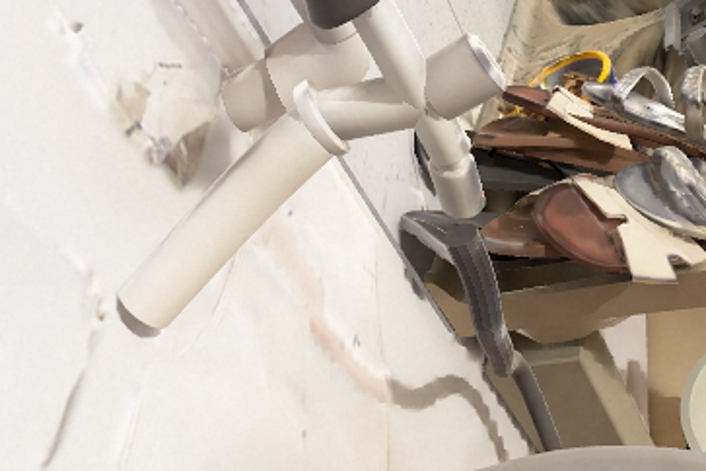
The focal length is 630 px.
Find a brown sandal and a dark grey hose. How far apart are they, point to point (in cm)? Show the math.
Brown sandal: pixel (576, 226), depth ≈ 49.9 cm
Dark grey hose: pixel (493, 341), depth ≈ 37.3 cm
Offset across the image ≈ 10.6 cm
Depth offset = 49.9 - 37.3 = 12.6 cm
Distance = √(offset across the image² + depth offset²) = √(10.6² + 12.6²) = 16.5 cm
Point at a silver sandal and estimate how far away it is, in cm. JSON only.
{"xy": [646, 109], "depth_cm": 63.9}
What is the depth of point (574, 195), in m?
0.519
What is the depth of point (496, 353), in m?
0.391
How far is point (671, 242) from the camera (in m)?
0.501
